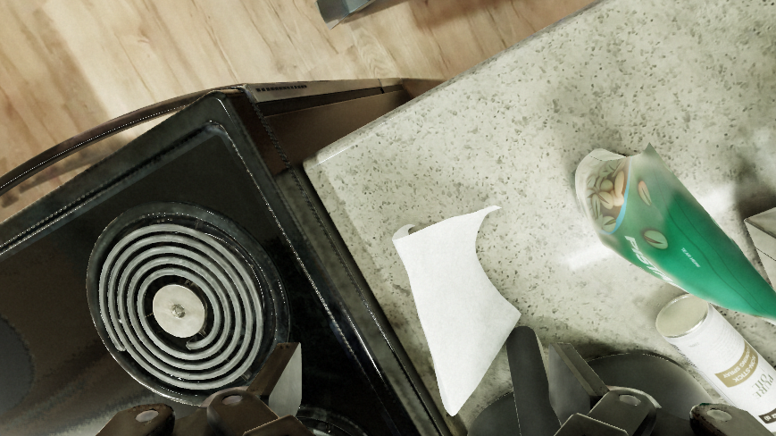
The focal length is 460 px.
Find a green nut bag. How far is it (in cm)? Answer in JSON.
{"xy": [691, 241], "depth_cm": 29.0}
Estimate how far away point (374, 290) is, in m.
0.509
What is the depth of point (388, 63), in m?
1.319
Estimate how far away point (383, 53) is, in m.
1.315
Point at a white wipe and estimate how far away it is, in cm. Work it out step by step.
Pixel: (442, 283)
Edges: (445, 219), (481, 380)
Size in pixels = sqrt((481 - 445)**2 + (380 - 219)**2) = 165 px
Physical size ~ 14.4 cm
Depth = focal length * physical size / size in pixels = 460 * 14.4 / 165 = 40.1 cm
